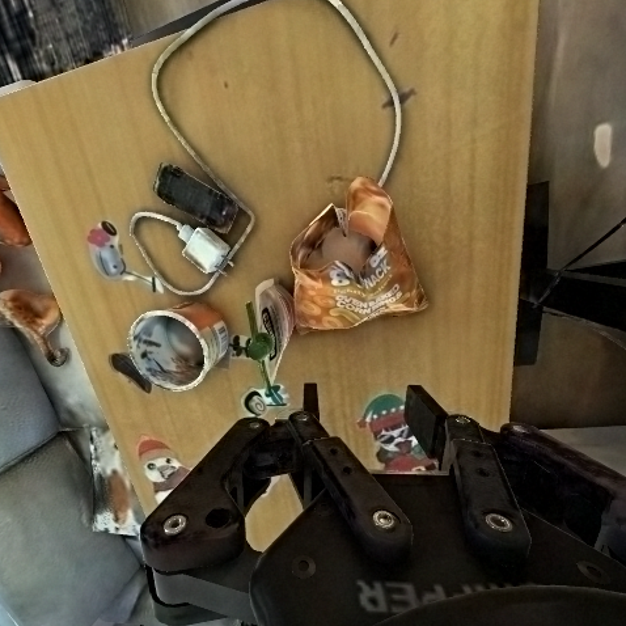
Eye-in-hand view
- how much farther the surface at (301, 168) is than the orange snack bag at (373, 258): 7 cm
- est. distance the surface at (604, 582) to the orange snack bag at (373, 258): 19 cm
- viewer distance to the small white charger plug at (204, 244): 29 cm
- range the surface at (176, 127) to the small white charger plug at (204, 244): 11 cm
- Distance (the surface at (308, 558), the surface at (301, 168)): 30 cm
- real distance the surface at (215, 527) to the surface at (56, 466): 148 cm
